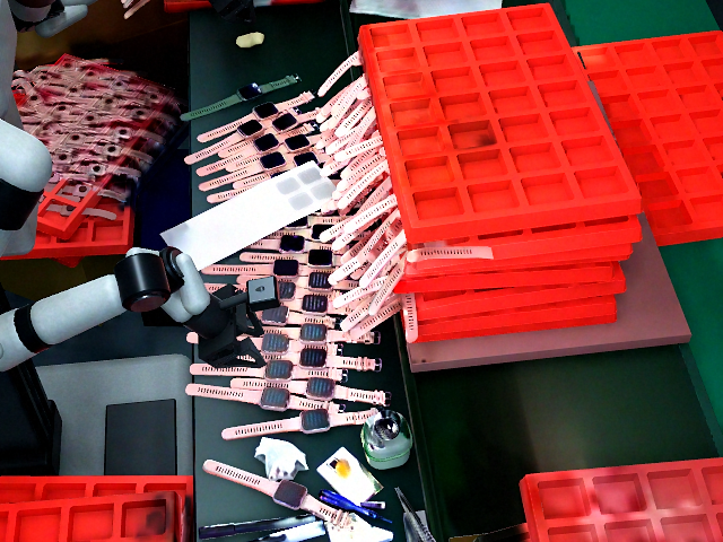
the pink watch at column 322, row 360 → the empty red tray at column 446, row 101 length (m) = 0.45
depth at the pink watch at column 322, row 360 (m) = 1.73
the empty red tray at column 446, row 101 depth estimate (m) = 1.70
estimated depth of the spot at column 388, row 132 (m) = 1.64
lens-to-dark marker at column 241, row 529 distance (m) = 1.55
